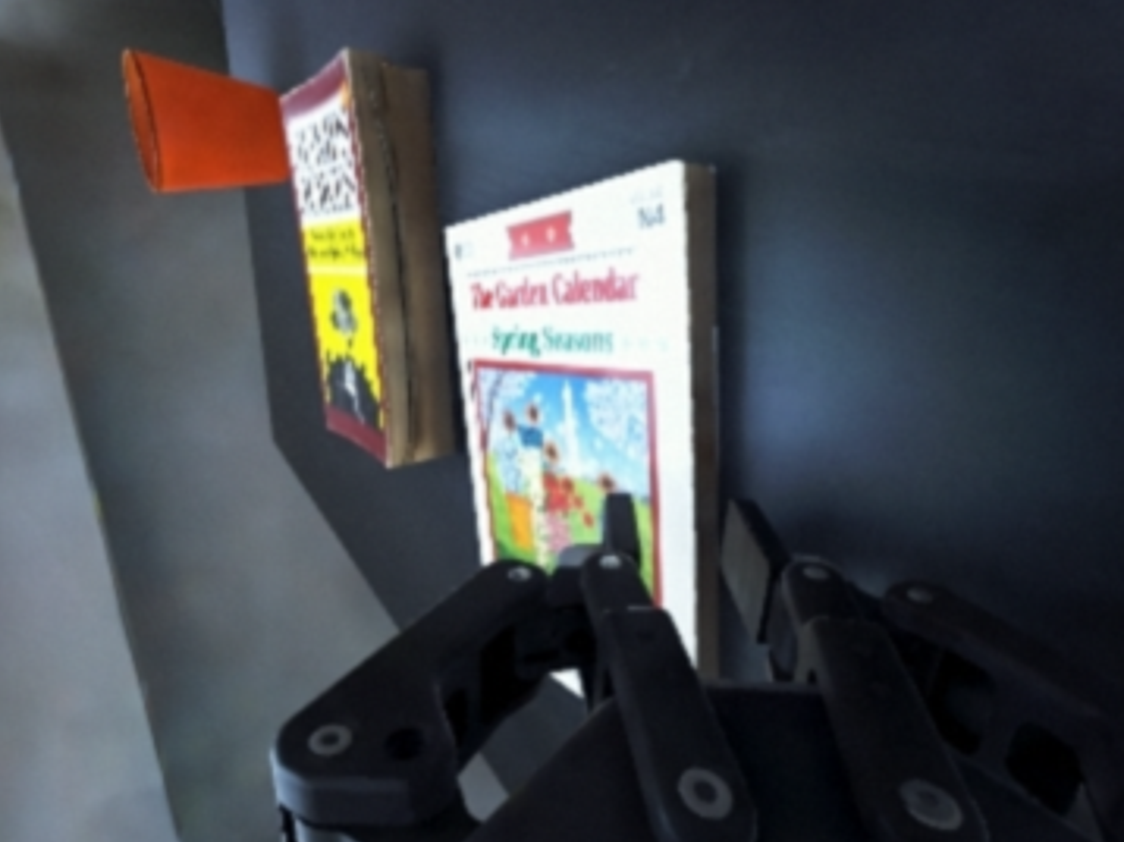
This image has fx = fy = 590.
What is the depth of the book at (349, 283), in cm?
27.8
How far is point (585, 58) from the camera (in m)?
0.187
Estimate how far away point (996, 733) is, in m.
0.101
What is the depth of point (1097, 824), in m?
0.081
